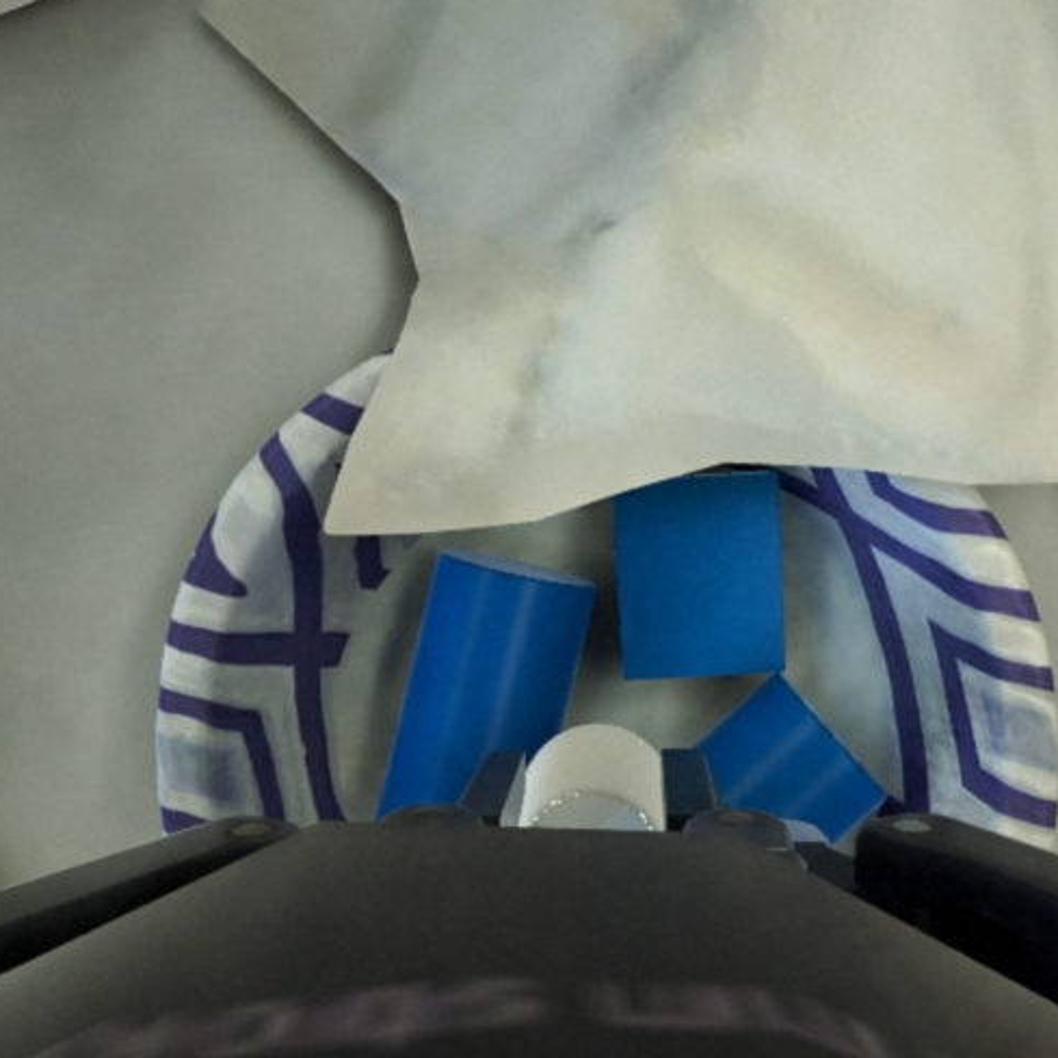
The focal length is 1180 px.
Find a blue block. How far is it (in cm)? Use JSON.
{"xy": [715, 615], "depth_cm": 21.0}
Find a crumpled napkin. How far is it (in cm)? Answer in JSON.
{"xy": [643, 16], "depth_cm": 21.4}
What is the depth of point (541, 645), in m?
0.200
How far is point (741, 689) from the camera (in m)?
0.226
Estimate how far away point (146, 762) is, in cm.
22.9
